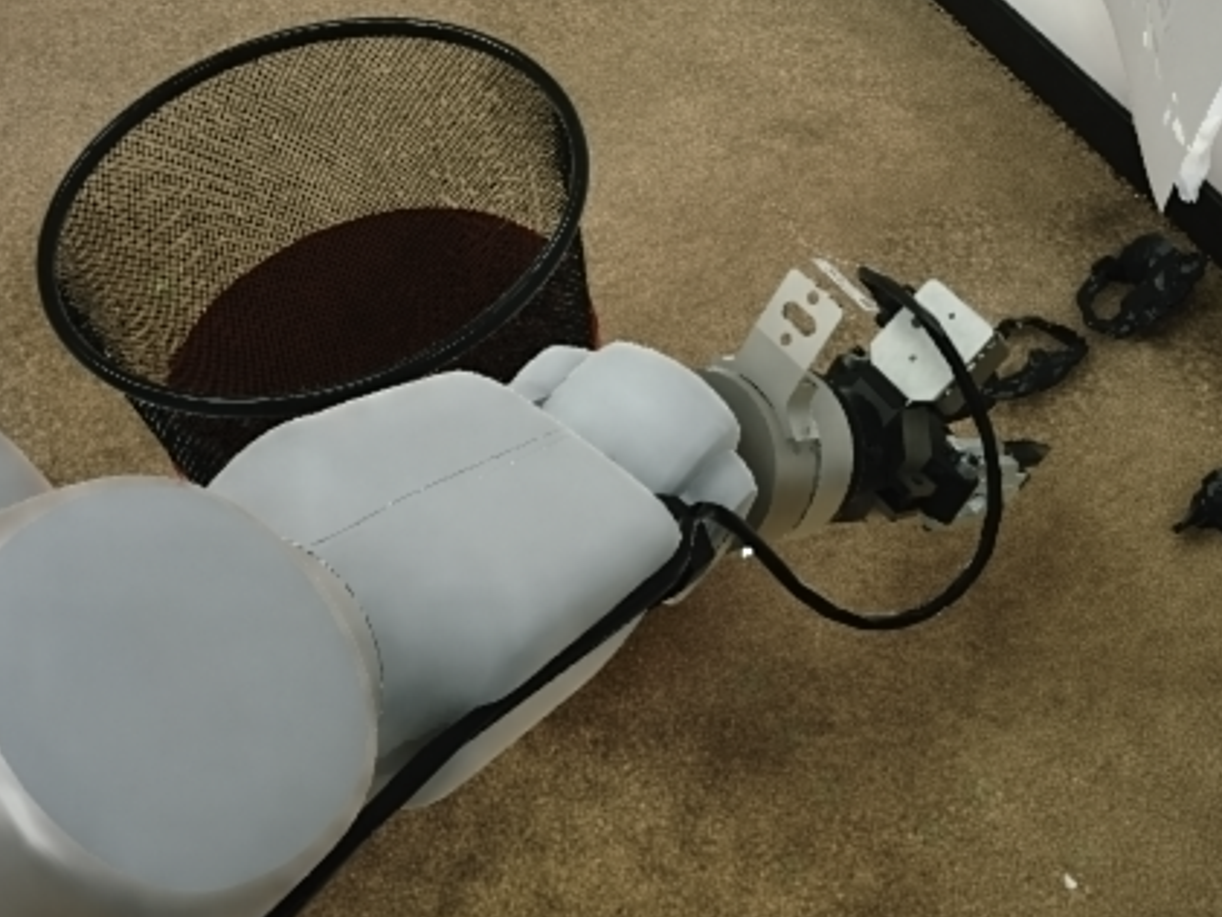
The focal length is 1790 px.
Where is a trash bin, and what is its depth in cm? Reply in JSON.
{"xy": [402, 280], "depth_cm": 94.2}
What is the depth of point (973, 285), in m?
1.057
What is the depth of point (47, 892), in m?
0.274
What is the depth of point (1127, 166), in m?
1.091
